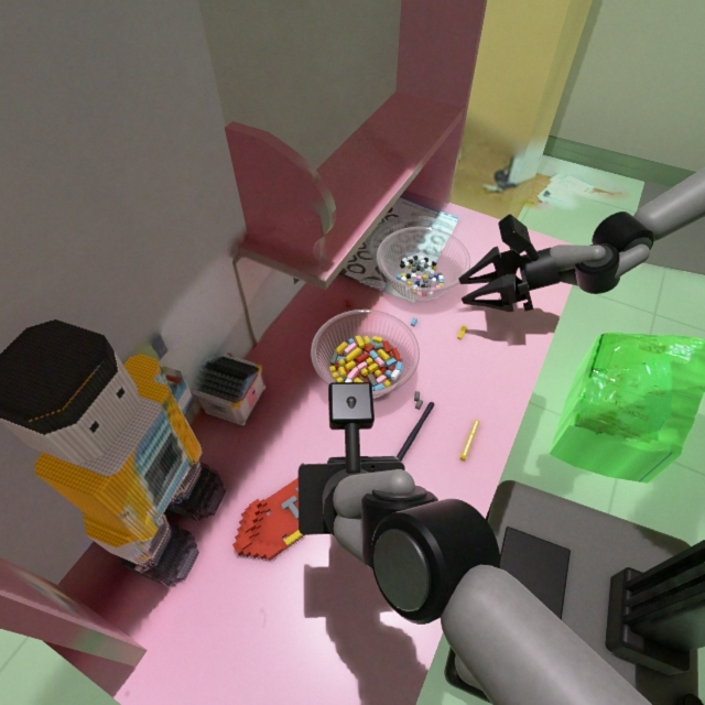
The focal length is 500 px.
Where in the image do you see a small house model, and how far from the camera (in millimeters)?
(229, 375), 705 millimeters

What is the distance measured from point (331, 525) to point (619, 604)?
0.916 m

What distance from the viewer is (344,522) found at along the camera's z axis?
0.402 meters

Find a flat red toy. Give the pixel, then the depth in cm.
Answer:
[256,521], 64.4 cm

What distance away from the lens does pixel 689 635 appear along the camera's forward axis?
0.883 m

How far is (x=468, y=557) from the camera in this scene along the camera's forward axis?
290 millimetres

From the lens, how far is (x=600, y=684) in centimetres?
23.0

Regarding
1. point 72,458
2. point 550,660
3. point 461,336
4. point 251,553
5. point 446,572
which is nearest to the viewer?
point 550,660

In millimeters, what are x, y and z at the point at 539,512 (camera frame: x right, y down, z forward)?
(456, 392, 1212)

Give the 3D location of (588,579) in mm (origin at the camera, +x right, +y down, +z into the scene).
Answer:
(533, 513, 1119)

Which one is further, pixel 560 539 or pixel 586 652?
pixel 560 539

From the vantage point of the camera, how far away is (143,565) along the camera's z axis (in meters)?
0.571

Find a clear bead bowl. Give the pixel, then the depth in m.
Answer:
[408, 339], 0.779 m

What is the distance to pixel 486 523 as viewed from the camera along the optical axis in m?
0.313

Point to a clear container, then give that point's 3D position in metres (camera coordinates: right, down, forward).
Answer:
(456, 252), at (0.190, -0.182, 0.906)

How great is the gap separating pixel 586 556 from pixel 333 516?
976 mm

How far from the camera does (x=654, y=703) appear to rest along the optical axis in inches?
38.65

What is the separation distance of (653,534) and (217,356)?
43.52 inches

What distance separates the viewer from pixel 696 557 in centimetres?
82.5

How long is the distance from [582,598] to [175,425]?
1023mm

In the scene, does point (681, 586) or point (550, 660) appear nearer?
point (550, 660)
